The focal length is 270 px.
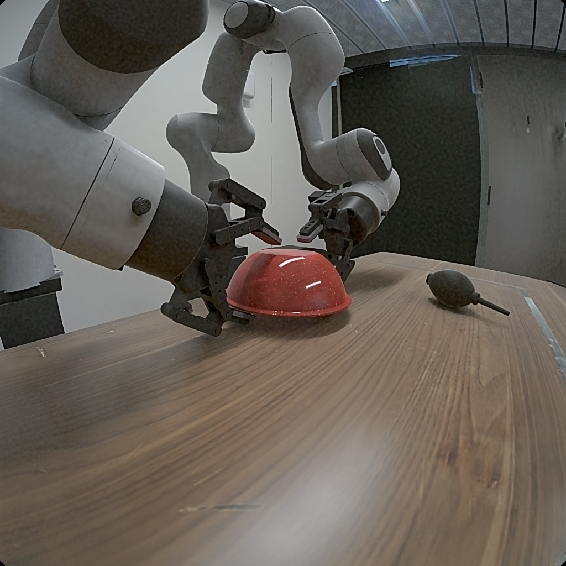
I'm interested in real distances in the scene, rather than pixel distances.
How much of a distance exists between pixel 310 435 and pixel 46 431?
0.171m

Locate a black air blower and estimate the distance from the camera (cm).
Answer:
(453, 293), 33.1 cm

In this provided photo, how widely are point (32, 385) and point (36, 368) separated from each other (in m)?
0.030

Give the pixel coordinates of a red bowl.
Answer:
(286, 292)

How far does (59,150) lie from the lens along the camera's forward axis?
103mm

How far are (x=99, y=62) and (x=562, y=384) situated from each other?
42.1 cm

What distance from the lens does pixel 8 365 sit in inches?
6.32

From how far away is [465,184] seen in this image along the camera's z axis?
1489mm

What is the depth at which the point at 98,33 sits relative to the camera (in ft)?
0.237

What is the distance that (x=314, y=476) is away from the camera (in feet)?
0.371

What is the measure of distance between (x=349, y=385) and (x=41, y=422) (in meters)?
0.227

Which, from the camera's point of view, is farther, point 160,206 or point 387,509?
point 160,206

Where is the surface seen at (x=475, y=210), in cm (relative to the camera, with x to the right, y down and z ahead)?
(129.9, -49.2, 148.7)

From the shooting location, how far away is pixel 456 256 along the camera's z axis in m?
1.648

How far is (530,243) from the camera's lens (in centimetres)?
124.8

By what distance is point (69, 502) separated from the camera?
0.072 meters

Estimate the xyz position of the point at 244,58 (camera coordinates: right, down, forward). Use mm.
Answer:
(-93, -543, 500)

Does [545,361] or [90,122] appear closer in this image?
[90,122]

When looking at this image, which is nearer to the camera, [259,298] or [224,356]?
[224,356]
